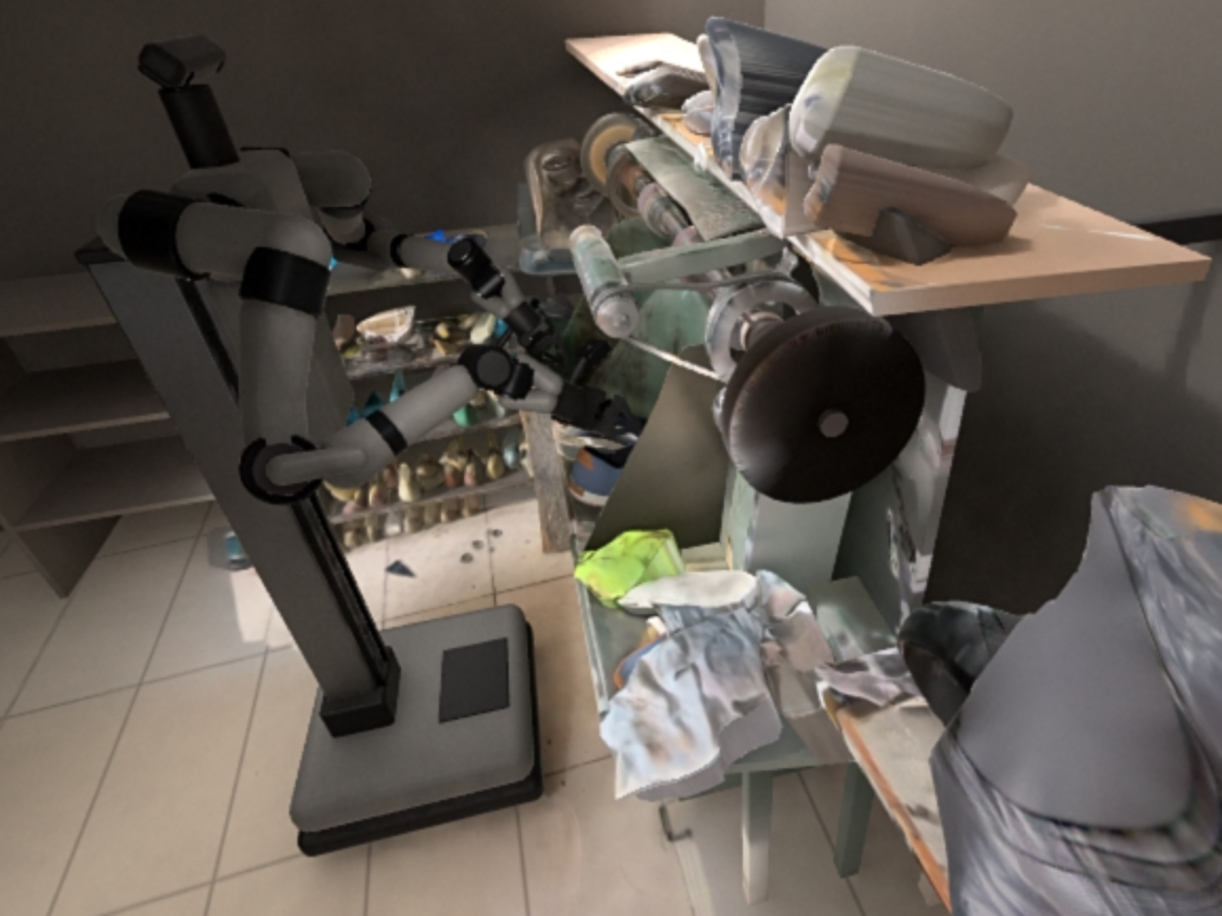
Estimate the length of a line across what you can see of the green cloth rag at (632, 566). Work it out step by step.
Physical size ~ 14.8 cm
Edges: (587, 588), (677, 546)
Size in the image = sqrt((677 - 587)**2 + (588 - 546)**2) = 99 px
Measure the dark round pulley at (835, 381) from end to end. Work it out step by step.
Physical size ~ 18.6 cm
Edges: (722, 404), (922, 364)
Size in the image = sqrt((922 - 722)**2 + (404 - 364)**2) = 204 px
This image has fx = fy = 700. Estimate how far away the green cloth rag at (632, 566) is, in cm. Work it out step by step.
Distance = focal length * physical size / size in the image = 700 * 14.8 / 99 = 104.6 cm
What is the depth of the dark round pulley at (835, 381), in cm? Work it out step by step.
Distance = focal length * physical size / size in the image = 700 * 18.6 / 204 = 63.8 cm
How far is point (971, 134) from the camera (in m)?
0.654
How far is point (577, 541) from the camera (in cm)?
116.2
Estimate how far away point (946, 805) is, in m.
0.656
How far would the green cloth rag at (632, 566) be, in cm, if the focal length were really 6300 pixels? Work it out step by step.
Distance = focal length * physical size / size in the image = 6300 * 14.8 / 99 = 941.8 cm
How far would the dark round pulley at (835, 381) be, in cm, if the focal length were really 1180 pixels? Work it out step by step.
Distance = focal length * physical size / size in the image = 1180 * 18.6 / 204 = 107.6 cm
